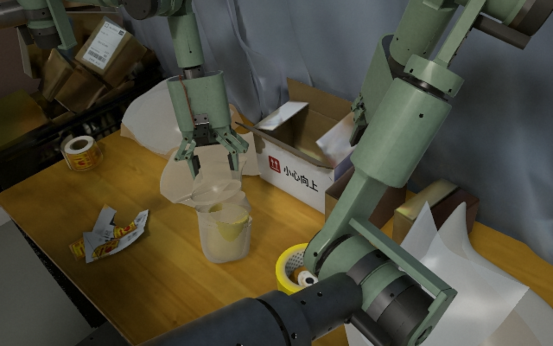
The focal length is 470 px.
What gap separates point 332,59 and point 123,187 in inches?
23.13

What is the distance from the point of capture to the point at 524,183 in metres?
0.772

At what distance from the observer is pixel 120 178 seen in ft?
3.784

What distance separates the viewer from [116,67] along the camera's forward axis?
1.283 meters

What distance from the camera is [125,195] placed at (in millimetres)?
1106

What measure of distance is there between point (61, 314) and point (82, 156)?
2.888ft

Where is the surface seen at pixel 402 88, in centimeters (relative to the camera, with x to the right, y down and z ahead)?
(11.8, -7.9, 43.8)

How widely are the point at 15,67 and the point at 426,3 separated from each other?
4.329 ft

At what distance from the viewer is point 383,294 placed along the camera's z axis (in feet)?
1.418

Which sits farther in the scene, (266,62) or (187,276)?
(266,62)

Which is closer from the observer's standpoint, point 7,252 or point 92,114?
point 92,114

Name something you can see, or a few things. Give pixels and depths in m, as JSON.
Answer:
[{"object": "flat white labels", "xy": [107, 221], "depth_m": 1.042}, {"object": "translucent container", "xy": [220, 184], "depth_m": 0.908}, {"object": "plain brown parcel", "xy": [76, 84], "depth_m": 1.282}]

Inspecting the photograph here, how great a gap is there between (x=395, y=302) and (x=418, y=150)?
0.473 feet

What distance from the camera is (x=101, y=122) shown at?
1350 millimetres

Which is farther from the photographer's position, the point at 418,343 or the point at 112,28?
the point at 112,28

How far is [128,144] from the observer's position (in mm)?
1256

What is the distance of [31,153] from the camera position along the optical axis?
1245 millimetres

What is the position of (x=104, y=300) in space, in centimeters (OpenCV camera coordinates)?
(-32.6, 24.2, 88.8)
